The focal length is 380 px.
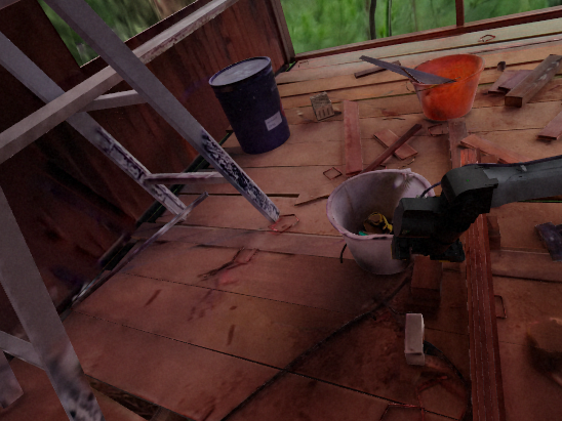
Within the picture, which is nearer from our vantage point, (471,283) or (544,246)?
(471,283)

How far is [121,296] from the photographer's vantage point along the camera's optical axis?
1376 mm

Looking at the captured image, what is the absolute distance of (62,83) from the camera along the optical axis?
4.769 feet

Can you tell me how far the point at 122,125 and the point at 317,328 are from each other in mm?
1254

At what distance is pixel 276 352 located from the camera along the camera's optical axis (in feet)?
3.26

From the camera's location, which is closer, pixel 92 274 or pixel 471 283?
pixel 471 283

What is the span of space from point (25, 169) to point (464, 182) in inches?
55.67

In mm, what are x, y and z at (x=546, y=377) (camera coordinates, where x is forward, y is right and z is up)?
(753, 540, -340)

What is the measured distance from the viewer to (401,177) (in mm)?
1078

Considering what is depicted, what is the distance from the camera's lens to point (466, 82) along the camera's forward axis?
145.1 centimetres

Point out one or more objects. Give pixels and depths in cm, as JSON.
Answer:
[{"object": "blue paint bucket", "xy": [257, 103], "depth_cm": 173.2}, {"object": "small white block", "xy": [413, 342], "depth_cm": 84.3}, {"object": "short brown wood block", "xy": [424, 267], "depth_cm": 100.1}, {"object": "orange bucket", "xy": [433, 101], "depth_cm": 154.5}]

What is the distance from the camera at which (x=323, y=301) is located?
1.07 m

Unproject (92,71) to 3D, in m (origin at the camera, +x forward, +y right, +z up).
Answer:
(1.558, -0.764, 0.566)

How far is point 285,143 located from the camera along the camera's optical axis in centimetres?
189.3

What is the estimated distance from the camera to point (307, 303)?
1087 mm

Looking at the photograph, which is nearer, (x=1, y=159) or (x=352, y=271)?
(x=1, y=159)

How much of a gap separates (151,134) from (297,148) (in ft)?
2.31

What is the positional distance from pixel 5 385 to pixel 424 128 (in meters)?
1.73
